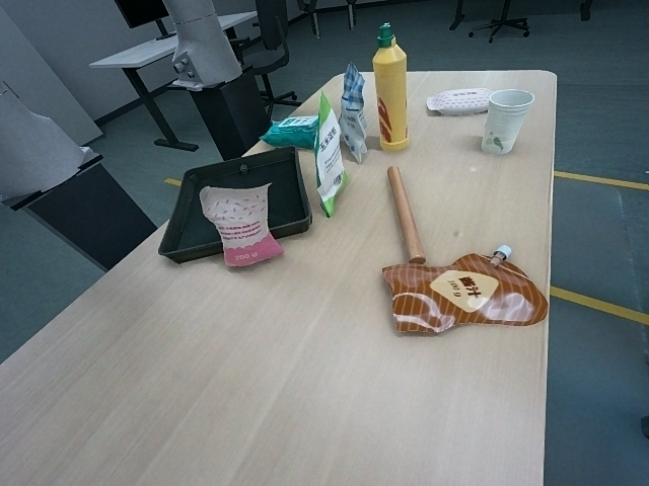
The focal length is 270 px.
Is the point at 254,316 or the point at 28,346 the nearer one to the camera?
the point at 254,316

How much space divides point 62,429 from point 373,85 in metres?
1.082

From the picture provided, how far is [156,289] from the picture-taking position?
0.475 meters

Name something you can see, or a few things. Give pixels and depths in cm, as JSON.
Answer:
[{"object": "brown sauce pouch", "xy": [482, 299], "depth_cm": 35.7}, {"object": "white paper cup", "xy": [506, 112], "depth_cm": 49.9}, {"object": "wooden rolling pin", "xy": [414, 251], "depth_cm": 40.6}, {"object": "yellow bottle", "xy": [395, 66], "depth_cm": 50.1}]

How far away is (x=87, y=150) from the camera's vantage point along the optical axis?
0.570 m

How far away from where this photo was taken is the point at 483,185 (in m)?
0.510

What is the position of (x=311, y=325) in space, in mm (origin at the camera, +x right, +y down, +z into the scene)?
(-18, 116, 382)

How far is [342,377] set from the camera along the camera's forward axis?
33.0 cm

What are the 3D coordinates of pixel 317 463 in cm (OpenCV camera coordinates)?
(-0.7, 22.7, 28.0)

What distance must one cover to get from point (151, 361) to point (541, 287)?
546mm

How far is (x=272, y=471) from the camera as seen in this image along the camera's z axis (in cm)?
28.2

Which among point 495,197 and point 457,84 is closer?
point 495,197

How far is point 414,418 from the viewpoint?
29.1 cm

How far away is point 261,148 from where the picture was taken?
75.6 cm

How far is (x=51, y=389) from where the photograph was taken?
1.259 feet

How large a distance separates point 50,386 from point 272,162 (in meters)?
0.563

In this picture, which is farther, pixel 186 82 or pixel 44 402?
pixel 186 82

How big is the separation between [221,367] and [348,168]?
0.465 meters
